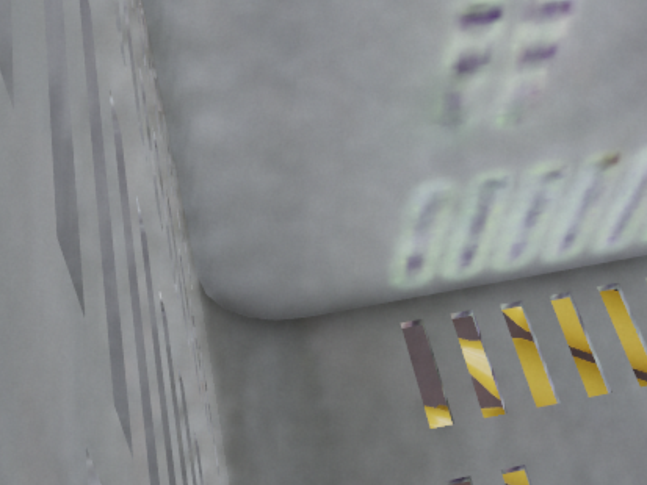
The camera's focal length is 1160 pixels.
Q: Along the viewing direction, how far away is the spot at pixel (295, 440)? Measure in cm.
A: 42.3 cm
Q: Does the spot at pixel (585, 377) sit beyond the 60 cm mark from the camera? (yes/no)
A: yes
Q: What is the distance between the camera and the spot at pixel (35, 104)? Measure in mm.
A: 75 mm
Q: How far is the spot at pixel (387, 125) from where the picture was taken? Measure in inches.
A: 15.2 in
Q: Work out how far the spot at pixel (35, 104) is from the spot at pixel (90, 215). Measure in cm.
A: 2.2 cm
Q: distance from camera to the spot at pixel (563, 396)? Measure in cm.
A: 43.3 cm
